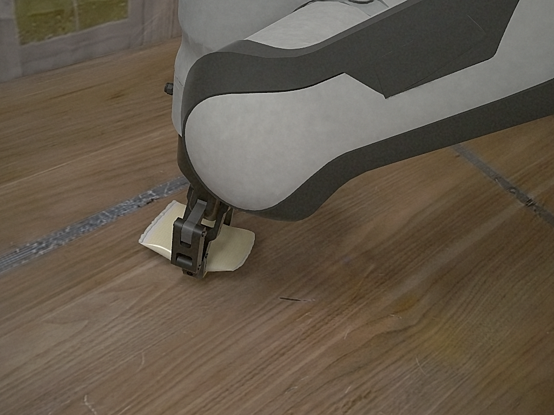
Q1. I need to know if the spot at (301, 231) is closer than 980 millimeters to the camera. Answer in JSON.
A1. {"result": true}

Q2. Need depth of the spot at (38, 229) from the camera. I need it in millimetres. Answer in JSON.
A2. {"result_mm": 599}

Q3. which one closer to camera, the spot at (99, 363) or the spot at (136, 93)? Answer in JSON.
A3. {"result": "spot at (99, 363)"}

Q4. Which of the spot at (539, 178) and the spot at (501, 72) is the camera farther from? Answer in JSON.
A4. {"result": "spot at (539, 178)"}

